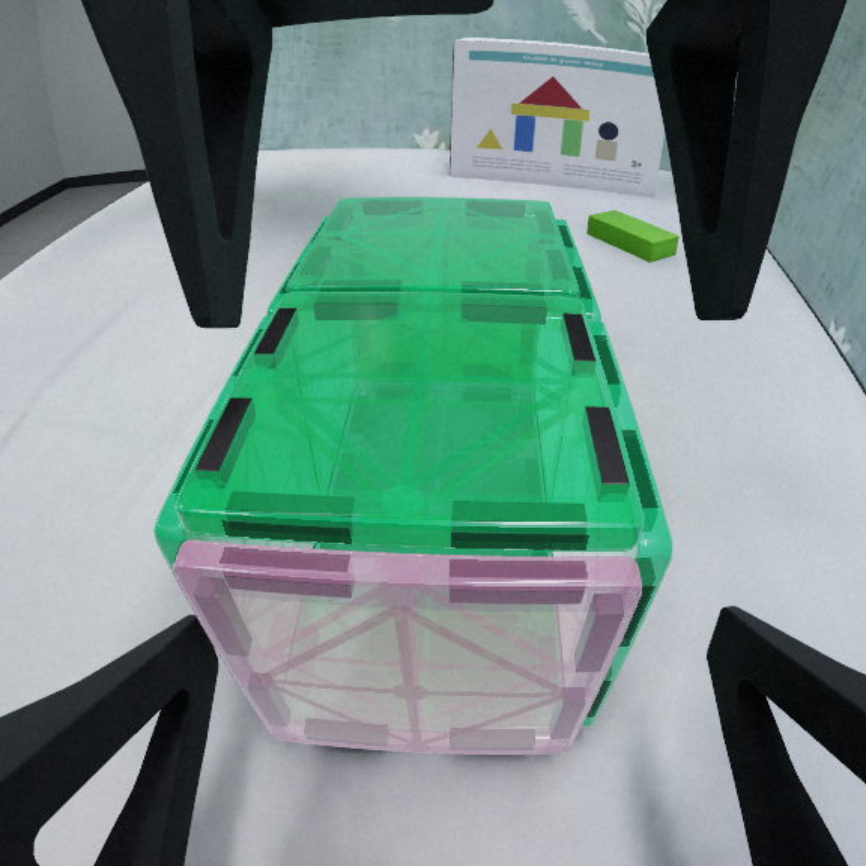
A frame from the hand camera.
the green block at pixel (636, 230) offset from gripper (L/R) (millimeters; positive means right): 123
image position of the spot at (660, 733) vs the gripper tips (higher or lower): lower
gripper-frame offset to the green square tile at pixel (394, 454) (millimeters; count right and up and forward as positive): (-11, 37, 7)
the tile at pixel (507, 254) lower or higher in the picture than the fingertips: higher
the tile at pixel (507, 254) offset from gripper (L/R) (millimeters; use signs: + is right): 14
